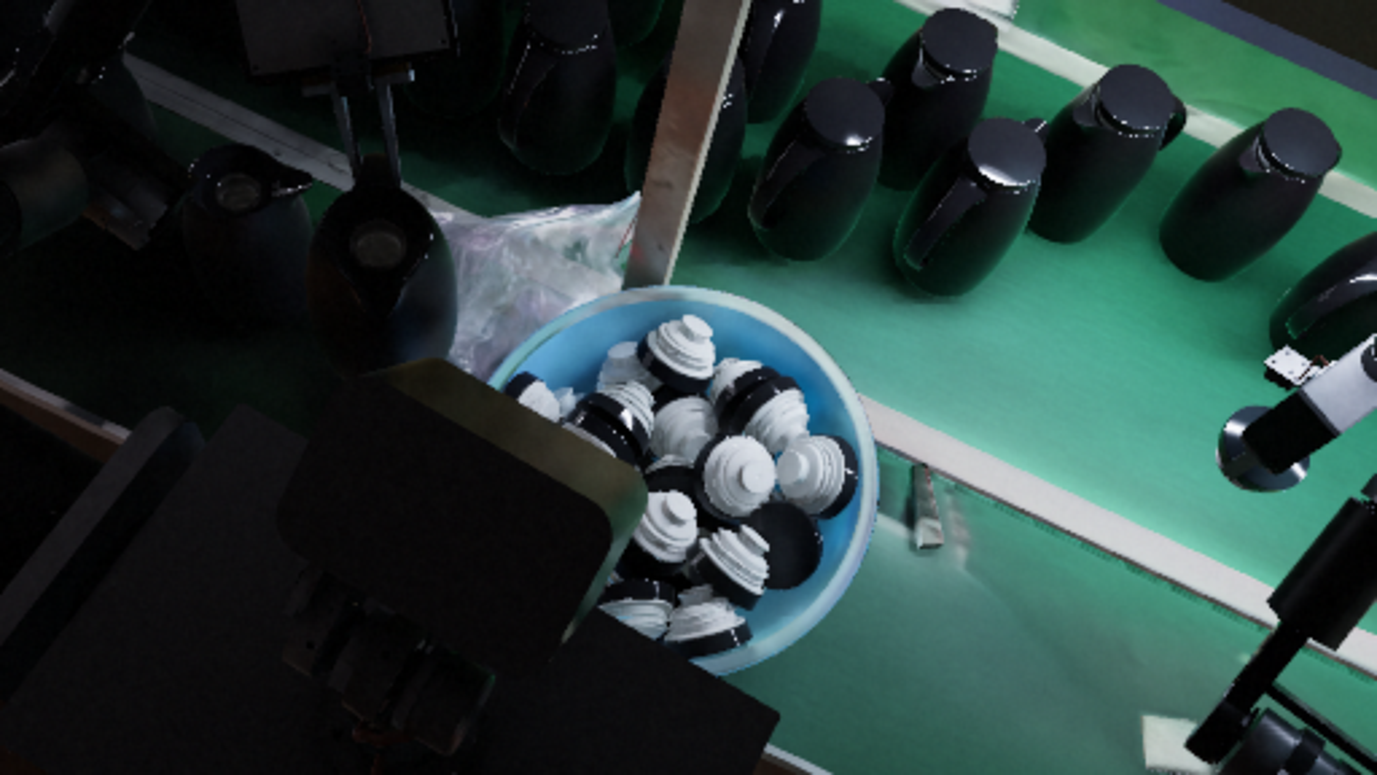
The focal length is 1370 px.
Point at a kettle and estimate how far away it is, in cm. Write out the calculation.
Pixel: (377, 251)
Edge pixels: (304, 276), (448, 248)
Size in pixels = √((448 - 304)² + (276 - 248)²) = 147 px
Real size ≈ 10.8 cm
Distance = focal length · real size / size in pixels = 1370 · 10.8 / 147 = 100.7 cm
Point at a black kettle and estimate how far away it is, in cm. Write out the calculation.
Pixel: (560, 84)
Edge pixels: (502, 87), (615, 101)
Size in pixels = √((615 - 502)² + (101 - 87)²) = 114 px
Real size ≈ 11.5 cm
Distance = focal length · real size / size in pixels = 1370 · 11.5 / 114 = 138.2 cm
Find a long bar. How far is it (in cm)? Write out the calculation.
Pixel: (657, 243)
Edge pixels: (653, 137), (706, 150)
Size in pixels = √((706 - 653)² + (150 - 137)²) = 55 px
Real size ≈ 4.5 cm
Distance = focal length · real size / size in pixels = 1370 · 4.5 / 55 = 112.1 cm
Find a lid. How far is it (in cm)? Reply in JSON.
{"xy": [601, 404], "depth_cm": 121.9}
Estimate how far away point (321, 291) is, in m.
1.003
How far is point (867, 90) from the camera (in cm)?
132.9
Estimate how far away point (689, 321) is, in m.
1.271
